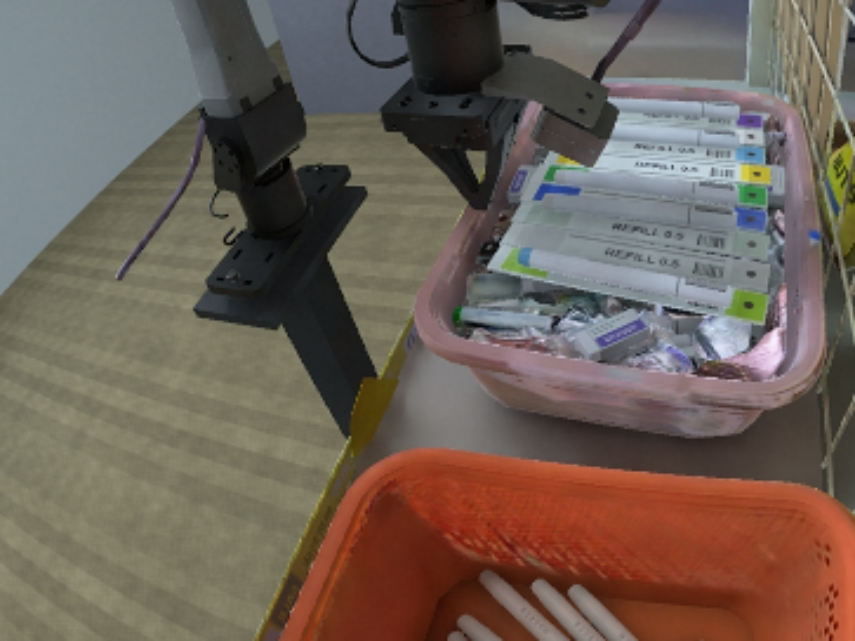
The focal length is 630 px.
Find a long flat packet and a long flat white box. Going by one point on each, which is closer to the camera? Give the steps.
Long flat packet: pixel (655, 163), depth ~ 48.8 cm
Long flat white box: pixel (712, 236), depth ~ 41.1 cm
Depths: 41.1 < 48.8
Answer: long flat white box
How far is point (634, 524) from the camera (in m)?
0.28
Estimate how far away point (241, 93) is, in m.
0.47
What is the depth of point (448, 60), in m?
0.34
